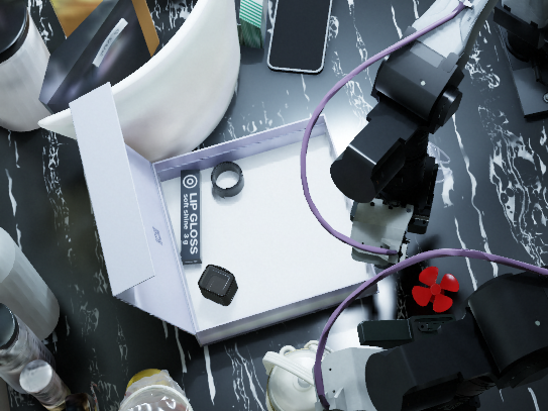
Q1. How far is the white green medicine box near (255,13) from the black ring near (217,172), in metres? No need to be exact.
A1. 0.2

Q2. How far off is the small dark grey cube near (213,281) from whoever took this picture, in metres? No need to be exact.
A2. 1.8

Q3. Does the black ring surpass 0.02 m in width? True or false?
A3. True

